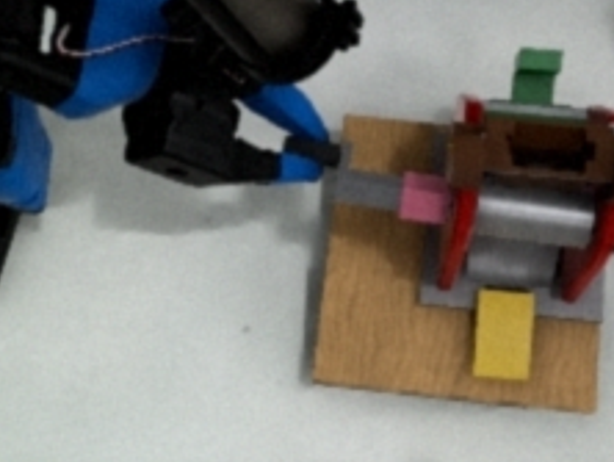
the roller at (549, 208) camera distance = 44.0 centimetres
the crank at (330, 153) camera depth = 47.5 centimetres
camera proximity the board at (438, 358) vs the hopper at (551, 145) = The hopper
the crank at (330, 153)–the yellow block at (501, 336) distance = 12.6 centimetres
depth difference (the point at (344, 305) farther than the point at (42, 9)) = 12.3 centimetres
less depth (the point at (457, 291) vs the point at (109, 12)) = The point at (109, 12)
more remote of the yellow block at (501, 336) and the point at (95, 51) = The yellow block at (501, 336)
the hopper at (551, 145) distance from the board at (438, 358) = 12.9 centimetres
